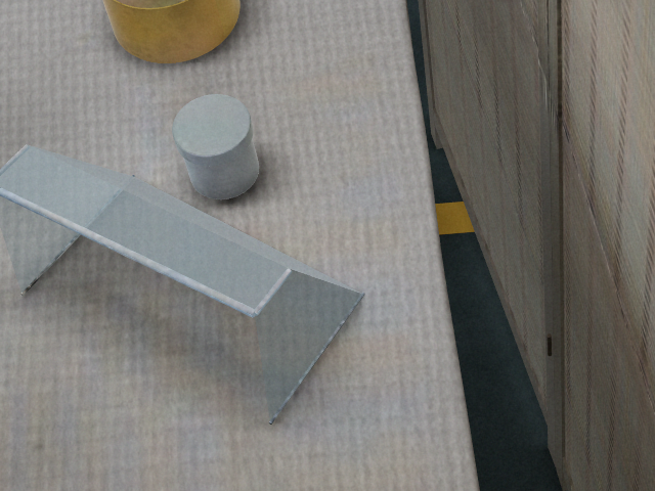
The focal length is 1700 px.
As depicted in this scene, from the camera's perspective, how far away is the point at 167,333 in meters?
1.047

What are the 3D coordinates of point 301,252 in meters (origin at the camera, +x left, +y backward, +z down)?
(0.016, -1.069, 0.004)

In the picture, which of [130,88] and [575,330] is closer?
[130,88]

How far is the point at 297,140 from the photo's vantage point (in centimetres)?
112.1

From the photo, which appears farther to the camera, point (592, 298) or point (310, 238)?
point (592, 298)

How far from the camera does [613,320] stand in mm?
1239

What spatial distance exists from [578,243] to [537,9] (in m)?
0.195

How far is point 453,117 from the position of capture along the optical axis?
1.871 meters

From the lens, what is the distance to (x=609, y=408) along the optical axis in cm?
135.4

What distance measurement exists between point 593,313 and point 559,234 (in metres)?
0.092

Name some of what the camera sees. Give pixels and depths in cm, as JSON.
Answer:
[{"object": "translucent plastic stand", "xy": [187, 236], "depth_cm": 95.9}, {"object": "small grey jar", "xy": [223, 188], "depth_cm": 108.9}]

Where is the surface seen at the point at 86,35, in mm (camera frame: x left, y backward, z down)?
(170, -1199, -148)

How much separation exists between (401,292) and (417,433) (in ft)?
0.324

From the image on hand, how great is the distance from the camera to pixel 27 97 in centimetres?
117.2

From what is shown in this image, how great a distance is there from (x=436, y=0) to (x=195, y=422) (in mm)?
862

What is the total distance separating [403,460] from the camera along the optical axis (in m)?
0.977

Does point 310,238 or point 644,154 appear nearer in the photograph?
point 644,154

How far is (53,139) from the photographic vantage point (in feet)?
3.765
